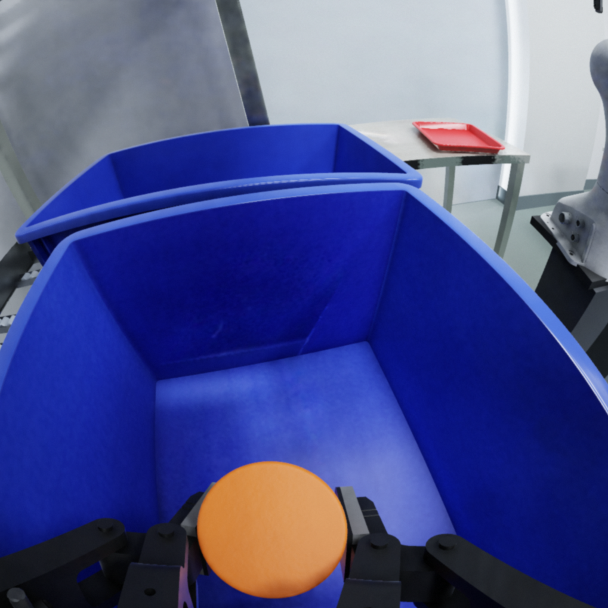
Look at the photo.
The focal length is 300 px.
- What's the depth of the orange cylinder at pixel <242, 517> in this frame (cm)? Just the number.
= 6.9
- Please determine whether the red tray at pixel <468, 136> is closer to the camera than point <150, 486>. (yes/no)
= No.
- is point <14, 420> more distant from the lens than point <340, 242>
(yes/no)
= No.
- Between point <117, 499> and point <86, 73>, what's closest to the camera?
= point <117, 499>
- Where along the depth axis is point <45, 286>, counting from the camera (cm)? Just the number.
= 17.1
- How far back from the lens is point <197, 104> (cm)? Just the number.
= 55.1
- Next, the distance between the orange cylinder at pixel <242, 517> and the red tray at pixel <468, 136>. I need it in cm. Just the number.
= 125.5
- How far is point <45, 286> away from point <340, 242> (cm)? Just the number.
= 27.6
